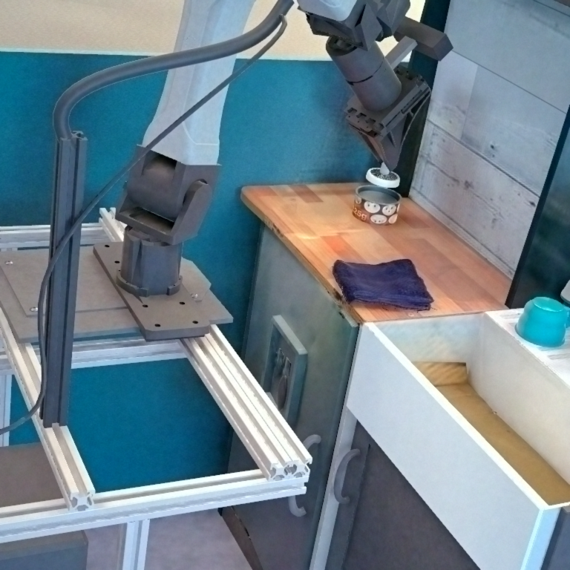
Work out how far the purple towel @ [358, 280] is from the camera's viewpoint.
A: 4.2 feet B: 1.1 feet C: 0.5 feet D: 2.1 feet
A
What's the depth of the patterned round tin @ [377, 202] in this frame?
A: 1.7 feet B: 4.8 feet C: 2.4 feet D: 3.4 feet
B
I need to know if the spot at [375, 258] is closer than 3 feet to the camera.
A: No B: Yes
A
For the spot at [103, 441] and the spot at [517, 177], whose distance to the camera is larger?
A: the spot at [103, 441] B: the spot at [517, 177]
A
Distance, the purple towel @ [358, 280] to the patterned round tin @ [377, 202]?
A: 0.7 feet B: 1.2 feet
A
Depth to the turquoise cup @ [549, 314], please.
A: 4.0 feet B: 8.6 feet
A
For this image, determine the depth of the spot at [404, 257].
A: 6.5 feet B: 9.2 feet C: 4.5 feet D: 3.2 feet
C
